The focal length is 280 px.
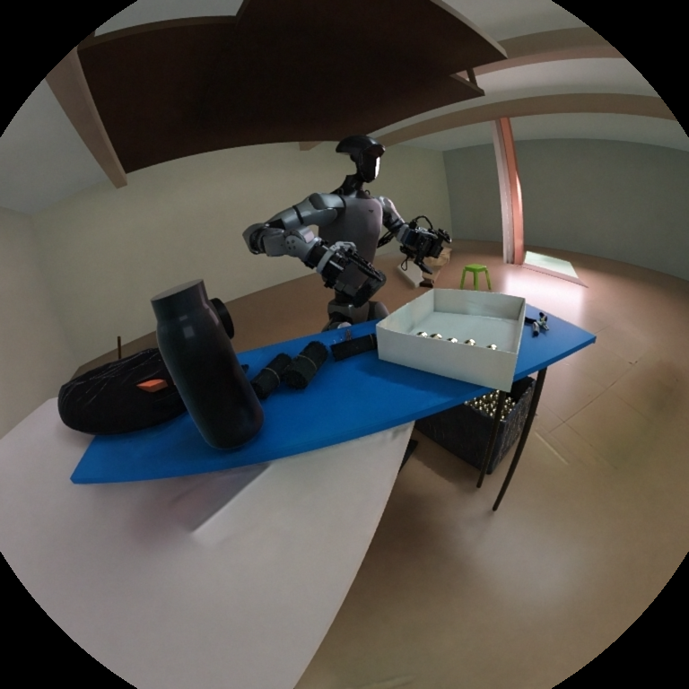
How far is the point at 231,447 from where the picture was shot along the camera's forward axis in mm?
377

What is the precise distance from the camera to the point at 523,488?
0.866 m

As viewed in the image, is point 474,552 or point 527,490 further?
point 527,490

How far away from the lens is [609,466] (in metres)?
0.758

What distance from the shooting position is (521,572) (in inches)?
22.26

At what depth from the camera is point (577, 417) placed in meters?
1.082

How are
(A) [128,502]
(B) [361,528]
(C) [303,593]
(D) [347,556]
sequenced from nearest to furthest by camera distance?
1. (C) [303,593]
2. (D) [347,556]
3. (B) [361,528]
4. (A) [128,502]

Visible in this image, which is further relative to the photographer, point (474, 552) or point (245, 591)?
point (474, 552)

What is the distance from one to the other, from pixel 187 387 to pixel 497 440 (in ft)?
3.333

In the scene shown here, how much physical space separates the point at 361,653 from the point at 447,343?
36.76 inches

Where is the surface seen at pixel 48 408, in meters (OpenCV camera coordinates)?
(-1.160, 0.252, 0.615)

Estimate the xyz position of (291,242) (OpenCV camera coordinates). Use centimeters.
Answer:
(-10.2, -19.5, 50.0)

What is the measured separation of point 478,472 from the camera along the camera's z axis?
3.314 ft

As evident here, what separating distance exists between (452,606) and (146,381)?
1053 mm

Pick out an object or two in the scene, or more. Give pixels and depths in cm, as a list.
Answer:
- white tray (476, 310): 67.2 cm
- black bag (94, 393): 43.7 cm
- dark bottle (208, 379): 33.2 cm

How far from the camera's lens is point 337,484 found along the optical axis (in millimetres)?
330

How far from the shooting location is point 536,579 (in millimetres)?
521

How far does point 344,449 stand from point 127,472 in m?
0.388
